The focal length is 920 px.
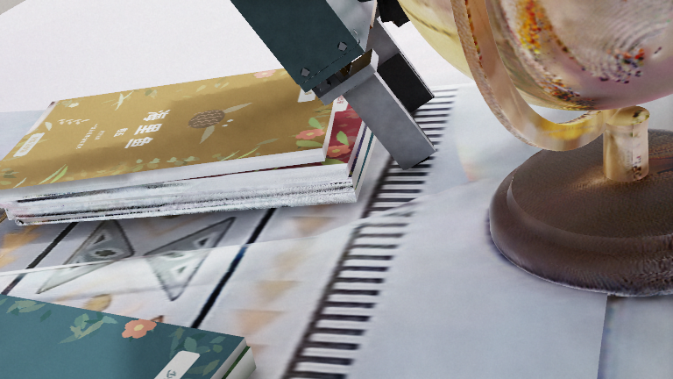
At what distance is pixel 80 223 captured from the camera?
1.952 feet

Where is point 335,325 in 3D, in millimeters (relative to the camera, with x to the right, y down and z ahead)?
(-1, 66, 447)

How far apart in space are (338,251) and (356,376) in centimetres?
11.0

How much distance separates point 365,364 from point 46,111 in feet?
1.30

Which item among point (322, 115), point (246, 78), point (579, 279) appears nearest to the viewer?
point (579, 279)

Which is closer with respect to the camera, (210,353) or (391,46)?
(210,353)

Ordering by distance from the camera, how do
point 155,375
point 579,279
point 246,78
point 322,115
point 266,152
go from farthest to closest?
1. point 246,78
2. point 322,115
3. point 266,152
4. point 579,279
5. point 155,375

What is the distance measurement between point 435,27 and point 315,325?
155 millimetres

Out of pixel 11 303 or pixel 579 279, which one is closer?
pixel 579 279

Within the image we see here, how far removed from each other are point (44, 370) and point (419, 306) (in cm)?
17.9

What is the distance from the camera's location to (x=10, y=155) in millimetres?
636

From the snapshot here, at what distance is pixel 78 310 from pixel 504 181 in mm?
239

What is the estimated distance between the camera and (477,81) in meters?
0.37

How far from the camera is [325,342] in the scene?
43.6cm

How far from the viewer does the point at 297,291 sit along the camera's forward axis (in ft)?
1.57

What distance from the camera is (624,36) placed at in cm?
35.1

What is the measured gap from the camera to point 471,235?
1.632ft

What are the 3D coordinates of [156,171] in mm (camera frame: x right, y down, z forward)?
(-110, -11, 562)

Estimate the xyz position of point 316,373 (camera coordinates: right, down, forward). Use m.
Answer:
(-0.009, 0.083, 0.416)

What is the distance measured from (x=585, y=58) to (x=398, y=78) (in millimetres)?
289

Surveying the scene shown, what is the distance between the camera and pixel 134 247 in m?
0.55

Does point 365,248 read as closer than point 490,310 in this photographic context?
No

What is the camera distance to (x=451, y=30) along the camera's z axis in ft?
1.26
